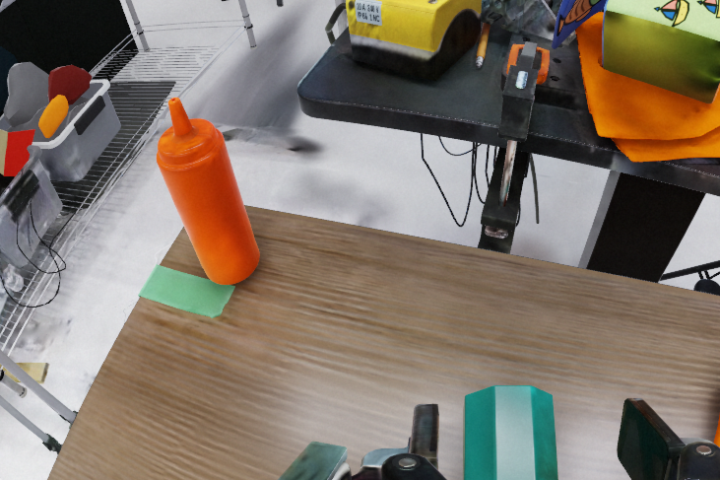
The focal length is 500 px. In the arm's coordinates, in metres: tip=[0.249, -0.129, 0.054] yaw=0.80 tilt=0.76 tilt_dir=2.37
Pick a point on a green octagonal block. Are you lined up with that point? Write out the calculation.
Green octagonal block: pixel (498, 474)
Going straight down, the gripper lands at: (519, 441)
Error right in the picture ≈ -0.008 m
Error up in the picture ≈ -0.013 m
Picture right, in the arm's axes = (cos(yaw), sin(yaw)) = (cos(0.80), sin(0.80)) = (0.697, 0.717)
Picture up, in the arm's axes = (-sin(yaw), cos(yaw)) = (-0.717, 0.697)
Move = error right × picture right + error up × picture up = -0.008 × (0.697, 0.717) + (-0.013) × (-0.717, 0.697) = (0.004, -0.015) m
Target = tip + move = (0.249, -0.129) + (0.004, -0.015) = (0.253, -0.144) m
Length of the move = √(0.004² + (-0.015)²) = 0.016 m
Lined up (within 0.02 m)? 0.016 < 0.02, so yes
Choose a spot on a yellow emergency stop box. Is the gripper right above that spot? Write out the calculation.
Yellow emergency stop box: pixel (427, 41)
Going straight down, the gripper lands at: (519, 441)
Error right in the picture ≈ -0.041 m
Error up in the picture ≈ 0.252 m
Picture right, in the arm's axes = (cos(yaw), sin(yaw)) = (cos(0.80), sin(0.80)) = (0.697, 0.717)
Picture up, in the arm's axes = (-sin(yaw), cos(yaw)) = (-0.717, 0.697)
Move = error right × picture right + error up × picture up = -0.041 × (0.697, 0.717) + 0.252 × (-0.717, 0.697) = (-0.209, 0.146) m
Target = tip + move = (0.249, -0.129) + (-0.209, 0.146) = (0.040, 0.017) m
Length of the move = √((-0.209)² + 0.146²) = 0.255 m
Lined up (within 0.02 m)? 0.255 ≥ 0.02, so no
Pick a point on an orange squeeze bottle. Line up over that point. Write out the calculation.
Orange squeeze bottle: pixel (191, 178)
Going straight down, the gripper lands at: (519, 441)
Error right in the picture ≈ -0.143 m
Error up in the picture ≈ 0.097 m
Picture right, in the arm's axes = (cos(yaw), sin(yaw)) = (cos(0.80), sin(0.80)) = (0.697, 0.717)
Picture up, in the arm's axes = (-sin(yaw), cos(yaw)) = (-0.717, 0.697)
Move = error right × picture right + error up × picture up = -0.143 × (0.697, 0.717) + 0.097 × (-0.717, 0.697) = (-0.169, -0.035) m
Target = tip + move = (0.249, -0.129) + (-0.169, -0.035) = (0.080, -0.164) m
Length of the move = √((-0.169)² + (-0.035)²) = 0.173 m
Lined up to begin with (within 0.02 m)? 0.173 ≥ 0.02, so no
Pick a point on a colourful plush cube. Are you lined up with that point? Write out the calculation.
Colourful plush cube: pixel (680, 25)
Going straight down, the gripper lands at: (519, 441)
Error right in the picture ≈ 0.100 m
Error up in the picture ≈ 0.190 m
Picture right, in the arm's axes = (cos(yaw), sin(yaw)) = (cos(0.80), sin(0.80)) = (0.697, 0.717)
Picture up, in the arm's axes = (-sin(yaw), cos(yaw)) = (-0.717, 0.697)
Move = error right × picture right + error up × picture up = 0.100 × (0.697, 0.717) + 0.190 × (-0.717, 0.697) = (-0.067, 0.204) m
Target = tip + move = (0.249, -0.129) + (-0.067, 0.204) = (0.182, 0.075) m
Length of the move = √((-0.067)² + 0.204²) = 0.215 m
Lined up (within 0.02 m)? 0.215 ≥ 0.02, so no
